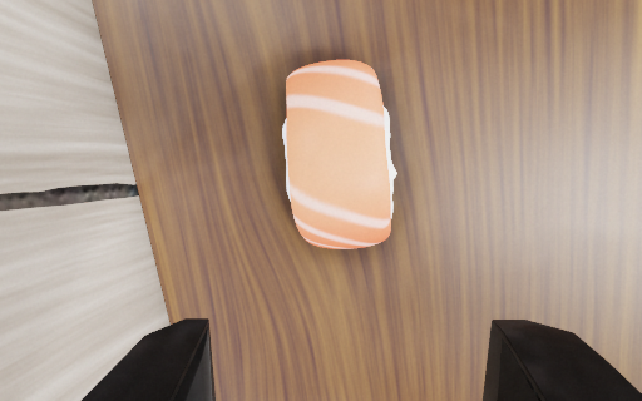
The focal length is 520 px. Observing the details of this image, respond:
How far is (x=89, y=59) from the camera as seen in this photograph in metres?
0.161

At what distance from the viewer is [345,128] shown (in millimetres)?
148

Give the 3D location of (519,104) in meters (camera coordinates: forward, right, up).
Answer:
(0.163, 0.062, 0.030)

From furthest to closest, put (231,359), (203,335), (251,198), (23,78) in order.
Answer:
(231,359), (251,198), (23,78), (203,335)

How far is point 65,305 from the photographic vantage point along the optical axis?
13.9cm

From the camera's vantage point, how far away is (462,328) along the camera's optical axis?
190 millimetres

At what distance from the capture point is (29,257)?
0.126 m

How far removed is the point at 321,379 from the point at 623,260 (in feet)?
0.382

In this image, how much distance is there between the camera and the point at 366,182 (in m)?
0.151

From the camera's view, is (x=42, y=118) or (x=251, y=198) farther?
(x=251, y=198)

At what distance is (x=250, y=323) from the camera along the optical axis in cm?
19.8

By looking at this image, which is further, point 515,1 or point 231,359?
point 231,359

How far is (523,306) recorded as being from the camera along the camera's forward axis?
0.608 ft

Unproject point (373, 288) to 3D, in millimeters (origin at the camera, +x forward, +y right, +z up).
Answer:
(188, 19, -32)

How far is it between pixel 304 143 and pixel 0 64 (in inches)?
3.02

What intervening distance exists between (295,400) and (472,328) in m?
0.075

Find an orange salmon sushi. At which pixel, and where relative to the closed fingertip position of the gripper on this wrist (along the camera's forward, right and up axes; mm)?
[355, 186], offset (50, 4, 39)

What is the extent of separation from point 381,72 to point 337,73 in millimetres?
20
